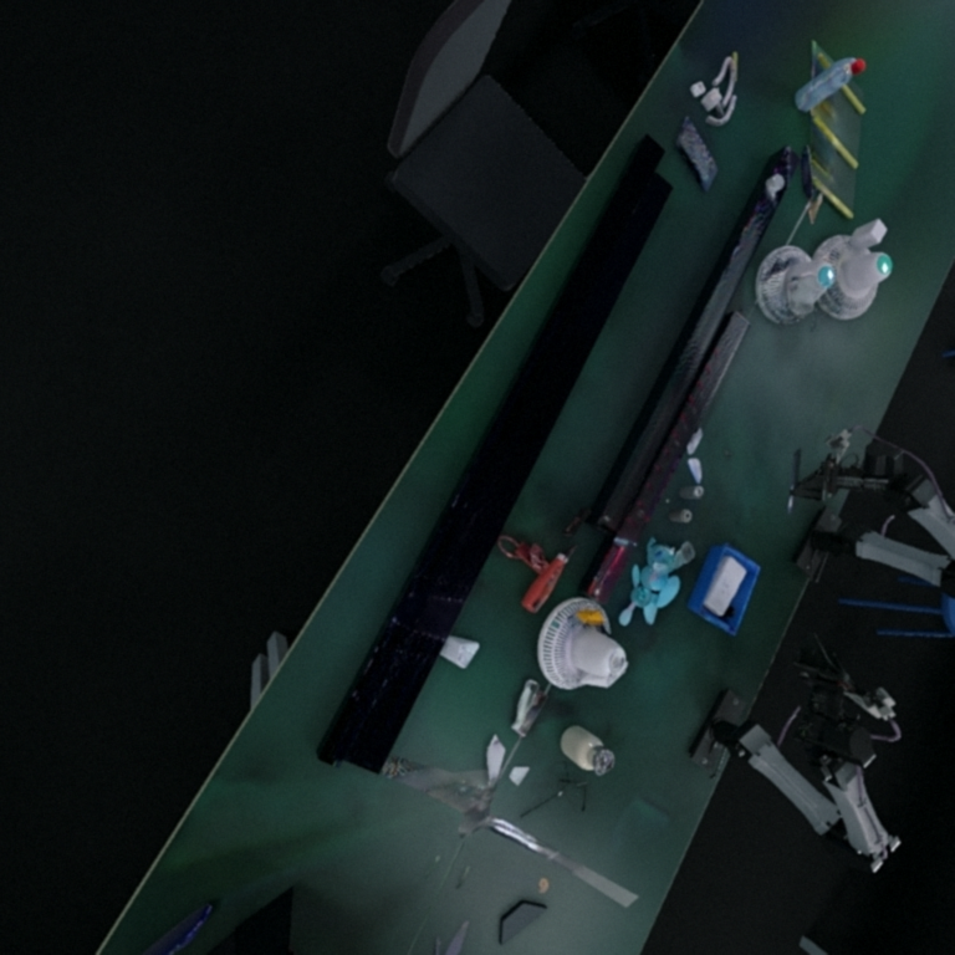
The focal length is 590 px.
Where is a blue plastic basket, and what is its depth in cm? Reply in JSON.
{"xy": [745, 591], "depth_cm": 158.0}
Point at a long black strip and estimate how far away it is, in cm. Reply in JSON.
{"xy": [520, 466], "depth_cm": 135.9}
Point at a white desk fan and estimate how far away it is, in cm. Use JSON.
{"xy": [857, 290], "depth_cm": 176.2}
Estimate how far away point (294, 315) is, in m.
1.969
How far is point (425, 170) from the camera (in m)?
1.668
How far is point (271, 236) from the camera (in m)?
1.955
